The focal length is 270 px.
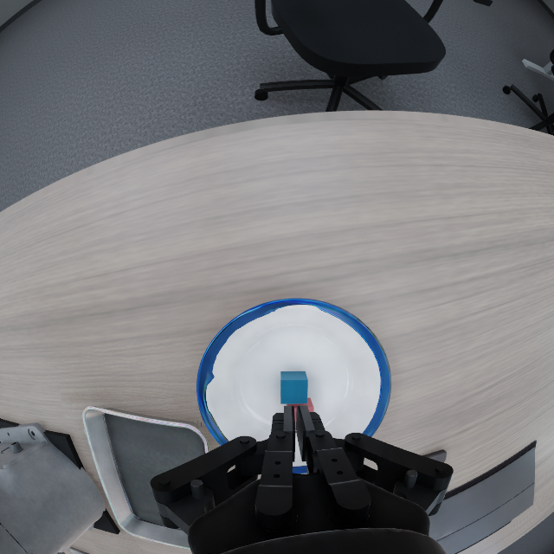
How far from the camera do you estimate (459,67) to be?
98.8 cm

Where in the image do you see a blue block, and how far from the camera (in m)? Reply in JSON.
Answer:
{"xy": [299, 389], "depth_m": 0.190}

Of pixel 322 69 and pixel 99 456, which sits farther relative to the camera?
pixel 322 69

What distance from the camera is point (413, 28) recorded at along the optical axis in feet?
1.640

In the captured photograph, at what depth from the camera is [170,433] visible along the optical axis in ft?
0.715

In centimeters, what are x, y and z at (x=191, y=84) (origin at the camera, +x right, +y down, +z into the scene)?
(-38.8, -87.6, 98.6)

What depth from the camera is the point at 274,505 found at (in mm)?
66

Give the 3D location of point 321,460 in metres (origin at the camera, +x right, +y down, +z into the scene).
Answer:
(0.018, 0.076, 0.094)

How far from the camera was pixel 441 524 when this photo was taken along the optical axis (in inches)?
8.36

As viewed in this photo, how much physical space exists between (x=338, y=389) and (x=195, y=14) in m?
1.863

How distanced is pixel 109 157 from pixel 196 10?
105.6 cm

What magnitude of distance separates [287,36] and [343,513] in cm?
87.0

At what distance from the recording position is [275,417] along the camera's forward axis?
0.509 ft

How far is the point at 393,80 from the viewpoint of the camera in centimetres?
98.4

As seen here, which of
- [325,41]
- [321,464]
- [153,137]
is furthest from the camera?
[153,137]

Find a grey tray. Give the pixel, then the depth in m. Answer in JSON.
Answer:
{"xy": [113, 489], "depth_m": 0.202}

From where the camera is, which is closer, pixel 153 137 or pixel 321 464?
pixel 321 464

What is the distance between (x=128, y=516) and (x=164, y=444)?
0.148 metres

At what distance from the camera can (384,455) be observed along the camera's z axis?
9.9 cm
